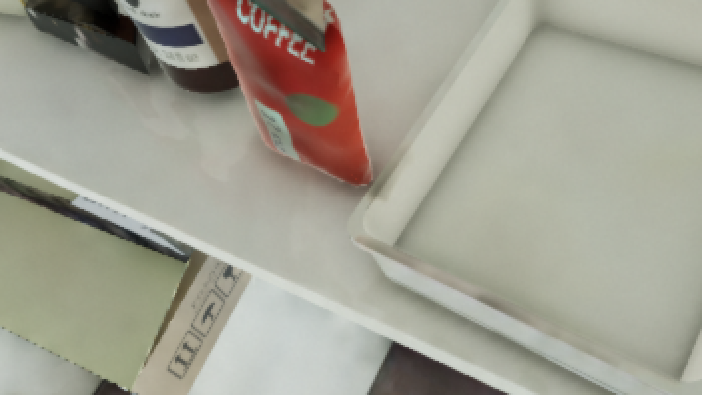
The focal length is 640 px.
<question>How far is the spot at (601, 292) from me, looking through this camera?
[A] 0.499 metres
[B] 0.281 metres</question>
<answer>B</answer>
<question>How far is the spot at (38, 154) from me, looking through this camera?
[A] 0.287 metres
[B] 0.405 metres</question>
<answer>B</answer>
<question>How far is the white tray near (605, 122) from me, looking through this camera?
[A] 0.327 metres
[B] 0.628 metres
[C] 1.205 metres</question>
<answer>A</answer>
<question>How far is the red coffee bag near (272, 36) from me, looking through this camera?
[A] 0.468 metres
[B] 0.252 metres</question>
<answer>B</answer>
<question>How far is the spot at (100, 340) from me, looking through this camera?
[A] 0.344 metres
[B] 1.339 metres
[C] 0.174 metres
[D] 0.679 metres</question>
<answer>D</answer>
